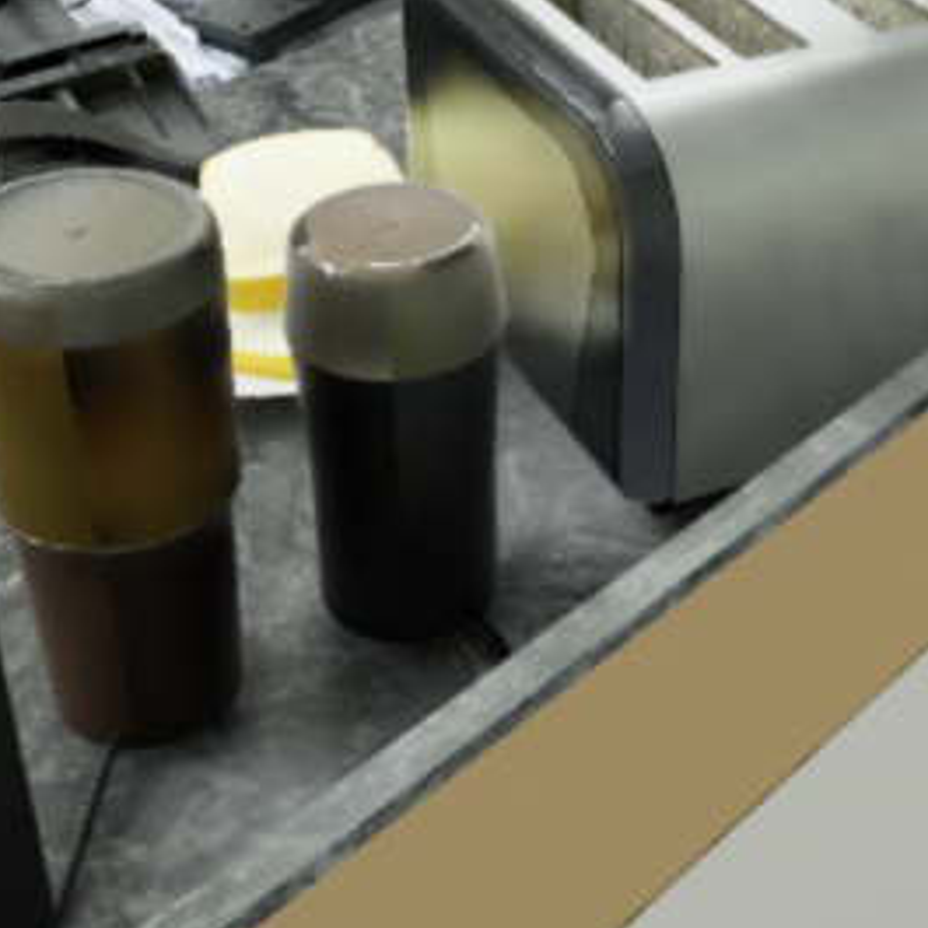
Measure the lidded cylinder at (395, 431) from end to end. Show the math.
True span ≈ 18.4 cm
Edges: (395, 182), (395, 643)
Apparent span = 643 - 182 = 461 px
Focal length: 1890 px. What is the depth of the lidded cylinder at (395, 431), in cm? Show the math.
Distance = focal length · true span / apparent span = 1890 · 18.4 / 461 = 75.4 cm
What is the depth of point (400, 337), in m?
0.676
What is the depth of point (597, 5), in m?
0.889
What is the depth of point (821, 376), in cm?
82.4
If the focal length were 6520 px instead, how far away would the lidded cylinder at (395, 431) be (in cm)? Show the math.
Distance = focal length · true span / apparent span = 6520 · 18.4 / 461 = 260.2 cm
